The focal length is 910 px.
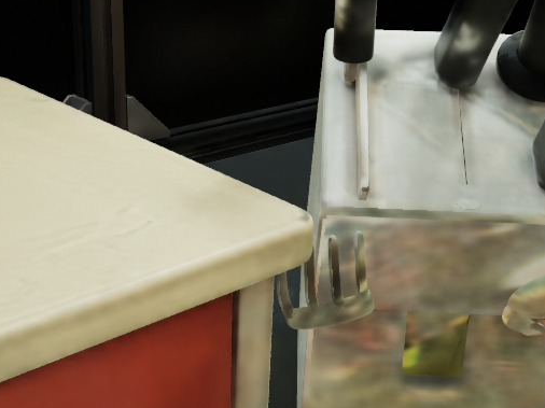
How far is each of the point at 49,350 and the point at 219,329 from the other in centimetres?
5.0

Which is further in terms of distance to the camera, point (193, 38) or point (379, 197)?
point (193, 38)

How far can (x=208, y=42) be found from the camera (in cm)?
54.9

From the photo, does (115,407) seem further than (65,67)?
No

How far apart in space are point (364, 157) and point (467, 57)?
0.039 m

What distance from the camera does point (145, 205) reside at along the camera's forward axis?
0.199 m

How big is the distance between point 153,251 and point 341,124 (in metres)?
0.077

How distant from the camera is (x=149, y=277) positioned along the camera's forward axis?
16.8cm

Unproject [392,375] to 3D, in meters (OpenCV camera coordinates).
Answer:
(0.034, 0.049, 0.262)

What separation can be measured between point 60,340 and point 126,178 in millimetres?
64

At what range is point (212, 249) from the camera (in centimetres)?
17.9

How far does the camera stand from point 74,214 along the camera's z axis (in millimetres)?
193

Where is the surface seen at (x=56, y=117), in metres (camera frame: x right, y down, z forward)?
(-0.060, -0.024, 0.254)

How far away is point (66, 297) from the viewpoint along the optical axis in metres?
0.159

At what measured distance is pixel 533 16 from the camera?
229 mm

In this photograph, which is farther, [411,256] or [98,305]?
[411,256]

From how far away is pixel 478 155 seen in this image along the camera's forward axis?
230 mm
